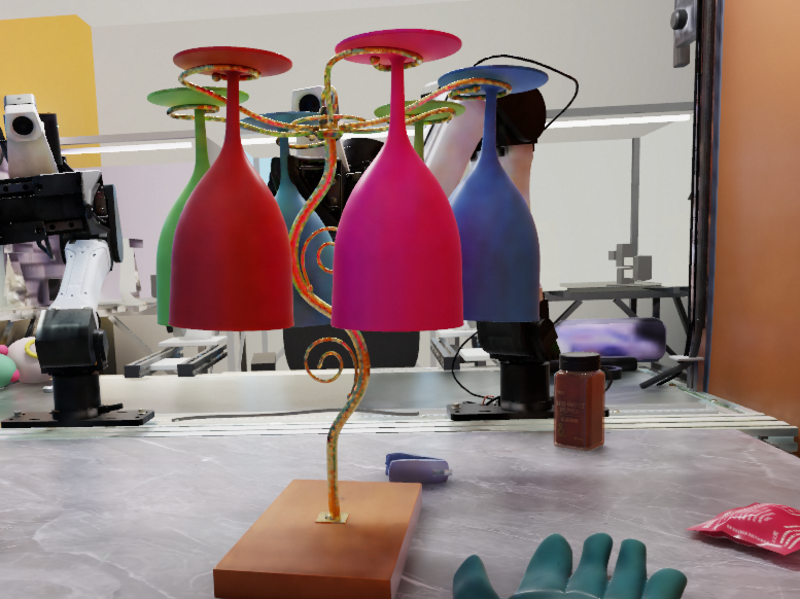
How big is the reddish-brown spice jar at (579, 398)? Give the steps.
Physical size ≈ 8.9 cm
Edges: (579, 371), (579, 450)
Size in the image = 450 − 371 = 79 px
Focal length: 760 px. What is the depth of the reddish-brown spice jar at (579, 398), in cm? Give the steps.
Distance = focal length × physical size ÷ size in the image = 760 × 8.9 ÷ 79 = 85.6 cm
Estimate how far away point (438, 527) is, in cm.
62.6
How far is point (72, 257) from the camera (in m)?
1.147
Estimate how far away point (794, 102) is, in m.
0.920
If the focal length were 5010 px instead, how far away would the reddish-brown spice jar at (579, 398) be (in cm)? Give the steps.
Distance = focal length × physical size ÷ size in the image = 5010 × 8.9 ÷ 79 = 564.4 cm
